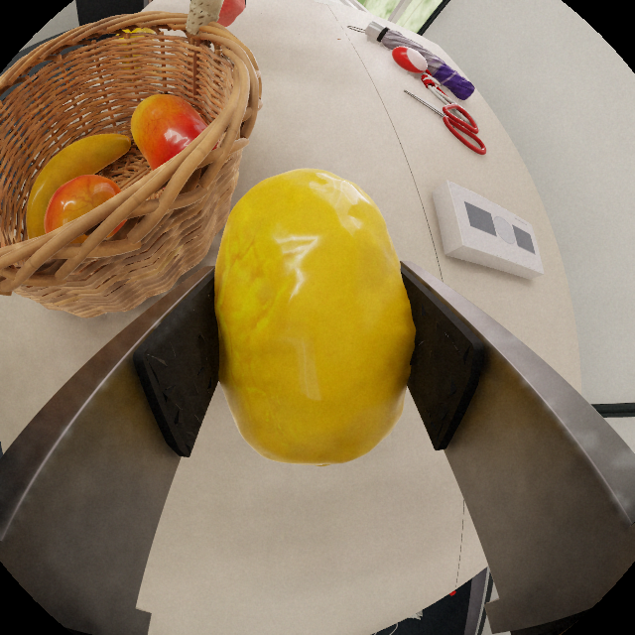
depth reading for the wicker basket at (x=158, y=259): 10 cm
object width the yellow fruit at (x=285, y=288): 4 cm
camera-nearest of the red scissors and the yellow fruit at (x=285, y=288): The yellow fruit
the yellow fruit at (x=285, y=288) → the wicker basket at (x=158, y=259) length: 8 cm
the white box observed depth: 24 cm
